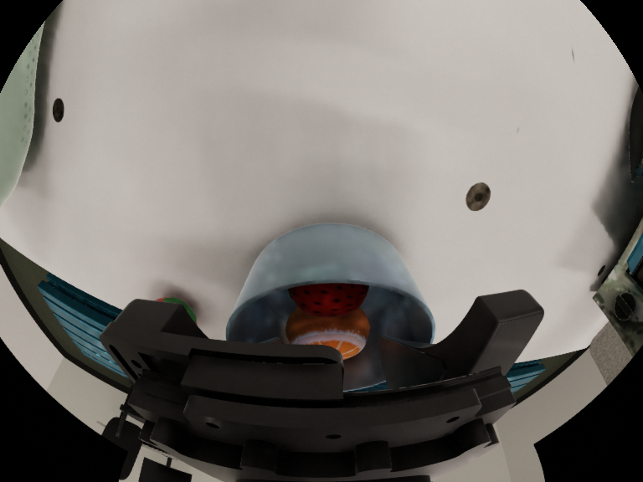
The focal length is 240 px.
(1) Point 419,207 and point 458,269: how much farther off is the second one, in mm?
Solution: 26 mm
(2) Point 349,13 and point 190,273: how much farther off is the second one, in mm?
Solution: 86 mm
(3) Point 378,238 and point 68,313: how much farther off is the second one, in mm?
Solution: 95 mm
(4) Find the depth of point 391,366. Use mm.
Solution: 121 mm
